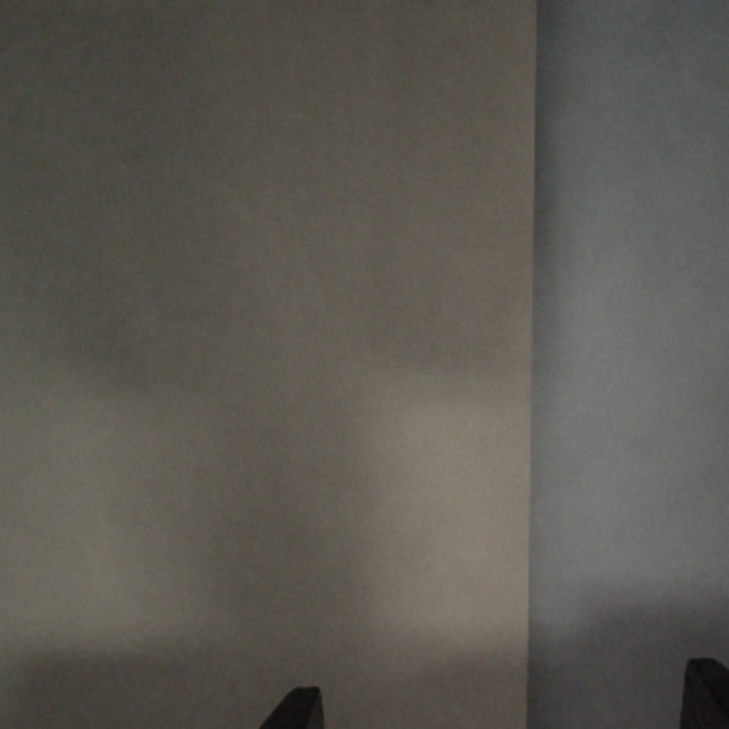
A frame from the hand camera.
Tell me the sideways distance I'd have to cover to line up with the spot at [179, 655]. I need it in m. 0.04 m to the left
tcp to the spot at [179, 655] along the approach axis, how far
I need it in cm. About 1 cm
